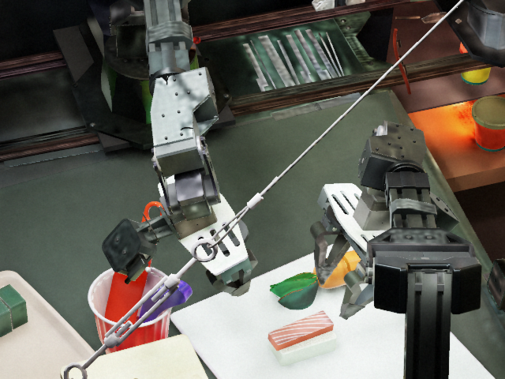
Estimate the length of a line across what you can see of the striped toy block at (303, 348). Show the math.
Physical size ~ 7.5 cm
Opposite edges: (273, 354), (336, 343)
Size in the image = sqrt((336 - 273)**2 + (354 - 343)**2) = 64 px
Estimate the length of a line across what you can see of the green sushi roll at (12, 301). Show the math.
Physical size ~ 5.0 cm
Opposite edges: (6, 285), (22, 324)
Size in the image = sqrt((22 - 6)**2 + (324 - 285)**2) = 42 px
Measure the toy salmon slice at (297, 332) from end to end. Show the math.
Physical size ~ 7.8 cm
Opposite edges: (270, 343), (330, 319)
Size in the image = sqrt((330 - 270)**2 + (343 - 319)**2) = 65 px
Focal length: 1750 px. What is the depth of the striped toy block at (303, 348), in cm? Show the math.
Distance = focal length * physical size / size in the image = 1750 * 7.5 / 64 = 205.1 cm
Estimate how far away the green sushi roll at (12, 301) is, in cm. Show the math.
Distance = focal length * physical size / size in the image = 1750 * 5.0 / 42 = 208.3 cm
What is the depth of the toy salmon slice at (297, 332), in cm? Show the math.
Distance = focal length * physical size / size in the image = 1750 * 7.8 / 65 = 210.0 cm
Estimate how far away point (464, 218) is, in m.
2.257
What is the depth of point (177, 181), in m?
1.833
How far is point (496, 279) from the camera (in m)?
2.136
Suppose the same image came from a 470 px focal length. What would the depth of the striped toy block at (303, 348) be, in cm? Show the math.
Distance = focal length * physical size / size in the image = 470 * 7.5 / 64 = 55.1 cm
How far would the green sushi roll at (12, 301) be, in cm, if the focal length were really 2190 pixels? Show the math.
Distance = focal length * physical size / size in the image = 2190 * 5.0 / 42 = 260.7 cm
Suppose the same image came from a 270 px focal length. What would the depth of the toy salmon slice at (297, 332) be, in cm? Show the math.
Distance = focal length * physical size / size in the image = 270 * 7.8 / 65 = 32.4 cm
